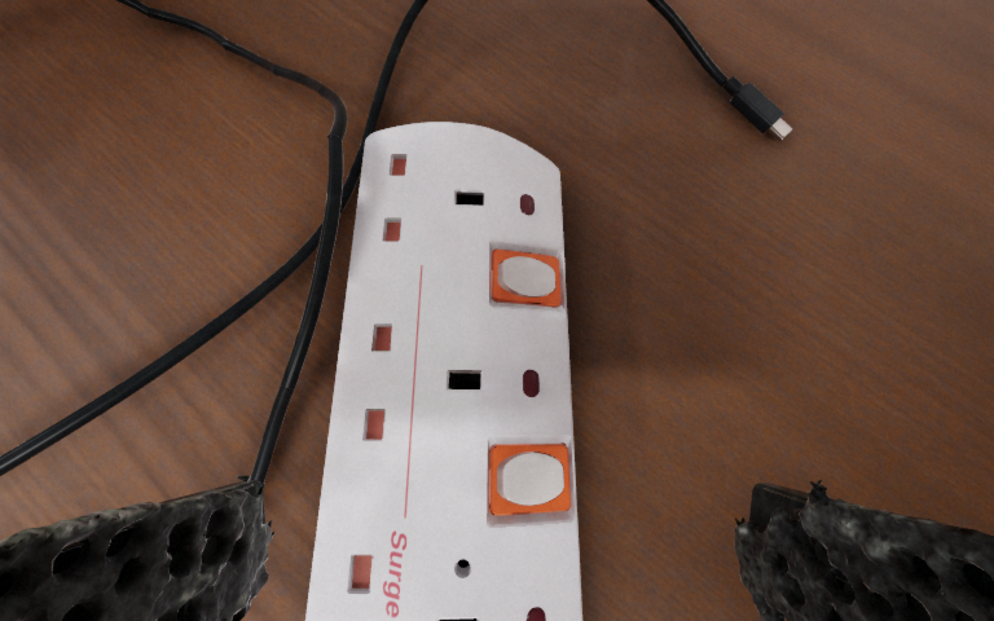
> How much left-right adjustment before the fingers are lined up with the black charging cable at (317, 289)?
Left 50 mm.
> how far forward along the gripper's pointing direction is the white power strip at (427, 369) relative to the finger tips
Approximately 29 mm.
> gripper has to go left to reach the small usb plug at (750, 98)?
No.
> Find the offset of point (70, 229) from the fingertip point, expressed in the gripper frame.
Left 154 mm / up 59 mm / forward 71 mm.
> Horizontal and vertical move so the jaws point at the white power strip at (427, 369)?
Left 20 mm / up 20 mm.
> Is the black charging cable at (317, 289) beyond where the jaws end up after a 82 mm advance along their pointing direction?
No.
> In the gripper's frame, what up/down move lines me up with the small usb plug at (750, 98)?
Up 114 mm.
